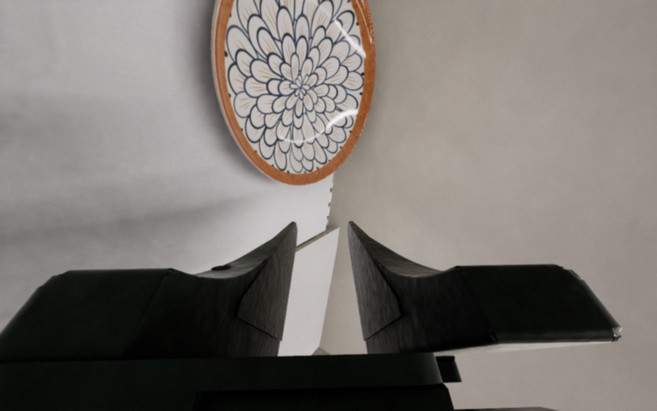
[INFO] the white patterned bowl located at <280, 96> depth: 7.9 in
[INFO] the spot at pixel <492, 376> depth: 14.2 in
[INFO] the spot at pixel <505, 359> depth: 13.3 in
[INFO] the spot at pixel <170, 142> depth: 6.2 in
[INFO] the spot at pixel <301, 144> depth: 9.5 in
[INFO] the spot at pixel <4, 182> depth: 4.3 in
